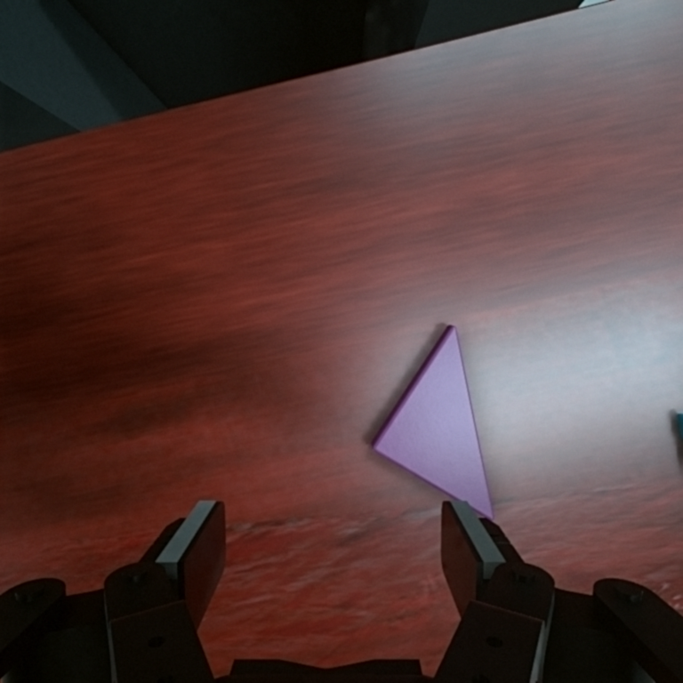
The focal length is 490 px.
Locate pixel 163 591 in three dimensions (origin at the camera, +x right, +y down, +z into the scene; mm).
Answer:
(-35, 50, 98)

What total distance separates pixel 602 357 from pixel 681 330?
3.9cm

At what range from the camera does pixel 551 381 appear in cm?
23.2

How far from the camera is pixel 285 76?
29.79 inches

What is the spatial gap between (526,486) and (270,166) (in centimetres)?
19.2

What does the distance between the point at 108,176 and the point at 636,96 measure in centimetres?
23.8

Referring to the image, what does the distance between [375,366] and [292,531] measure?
9.0cm

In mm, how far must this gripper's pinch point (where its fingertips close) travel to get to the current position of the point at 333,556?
103

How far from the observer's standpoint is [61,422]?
231mm

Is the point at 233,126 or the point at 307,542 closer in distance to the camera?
the point at 233,126

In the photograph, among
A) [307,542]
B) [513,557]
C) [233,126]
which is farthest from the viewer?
[307,542]

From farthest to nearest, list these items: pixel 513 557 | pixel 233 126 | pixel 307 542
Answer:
pixel 307 542 → pixel 233 126 → pixel 513 557

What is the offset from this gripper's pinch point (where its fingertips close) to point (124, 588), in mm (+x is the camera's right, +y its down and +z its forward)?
(-41, -8, -49)

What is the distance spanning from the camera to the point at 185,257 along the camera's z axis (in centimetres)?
22.4

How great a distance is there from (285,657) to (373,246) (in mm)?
206

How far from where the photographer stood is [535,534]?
24.0cm

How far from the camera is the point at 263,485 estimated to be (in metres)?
0.235

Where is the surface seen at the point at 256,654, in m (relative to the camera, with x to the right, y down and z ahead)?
(-0.042, 0.156, 0.244)

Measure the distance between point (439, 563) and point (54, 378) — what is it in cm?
20.3

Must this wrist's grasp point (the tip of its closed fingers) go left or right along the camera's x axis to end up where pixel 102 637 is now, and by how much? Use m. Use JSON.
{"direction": "left", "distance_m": 0.044}

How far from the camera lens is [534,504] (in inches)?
9.38

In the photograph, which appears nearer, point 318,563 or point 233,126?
point 233,126

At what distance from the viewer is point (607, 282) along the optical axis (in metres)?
0.228

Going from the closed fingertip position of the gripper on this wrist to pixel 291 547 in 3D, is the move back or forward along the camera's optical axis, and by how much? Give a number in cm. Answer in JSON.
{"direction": "forward", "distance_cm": 9.1}

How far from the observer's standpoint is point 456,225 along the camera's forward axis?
224 millimetres

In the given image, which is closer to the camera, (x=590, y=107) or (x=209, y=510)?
(x=209, y=510)

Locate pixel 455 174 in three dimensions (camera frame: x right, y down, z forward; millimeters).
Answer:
(51, -75, 222)
